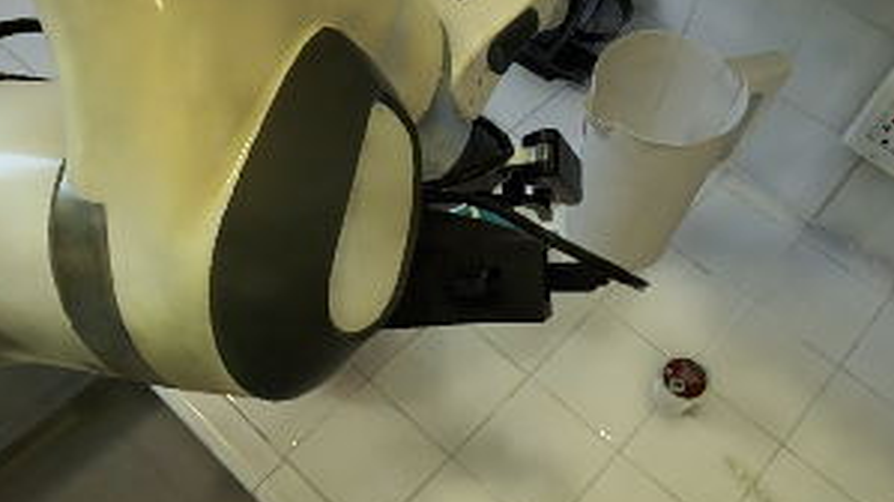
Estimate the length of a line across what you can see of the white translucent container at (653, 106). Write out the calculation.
True size ≈ 12.6 cm
Edges: (589, 90), (713, 170)
Apparent size = √((713 - 589)² + (170 - 90)²) = 148 px
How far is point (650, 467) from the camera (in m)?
0.622
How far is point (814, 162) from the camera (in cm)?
70.6
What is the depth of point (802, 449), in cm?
63.7
